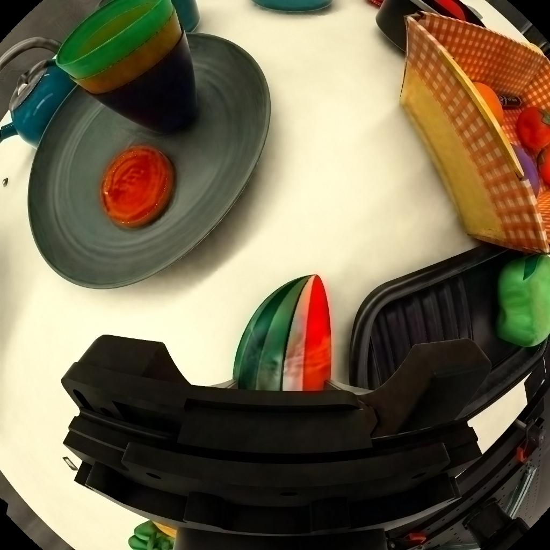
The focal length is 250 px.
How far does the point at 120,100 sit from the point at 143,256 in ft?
0.384

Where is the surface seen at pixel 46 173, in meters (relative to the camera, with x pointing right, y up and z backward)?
(-0.242, 0.107, -0.167)

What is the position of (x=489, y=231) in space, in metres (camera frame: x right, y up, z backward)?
(0.167, 0.034, -0.140)

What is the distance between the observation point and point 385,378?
6.98 inches

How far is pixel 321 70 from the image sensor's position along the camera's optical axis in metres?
0.179

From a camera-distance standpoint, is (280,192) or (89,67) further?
(280,192)

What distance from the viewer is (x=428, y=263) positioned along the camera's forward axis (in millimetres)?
178

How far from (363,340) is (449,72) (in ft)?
0.610

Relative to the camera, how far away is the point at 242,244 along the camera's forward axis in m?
0.182

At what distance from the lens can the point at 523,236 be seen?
0.100 meters

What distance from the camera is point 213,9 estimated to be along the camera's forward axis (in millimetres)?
181

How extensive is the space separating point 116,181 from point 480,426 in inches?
17.69

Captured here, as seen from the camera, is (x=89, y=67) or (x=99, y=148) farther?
(x=99, y=148)

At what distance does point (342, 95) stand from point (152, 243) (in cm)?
21.0

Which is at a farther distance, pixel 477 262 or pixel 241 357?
pixel 477 262

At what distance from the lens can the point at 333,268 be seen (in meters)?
0.180

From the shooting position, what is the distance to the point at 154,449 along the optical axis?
26mm
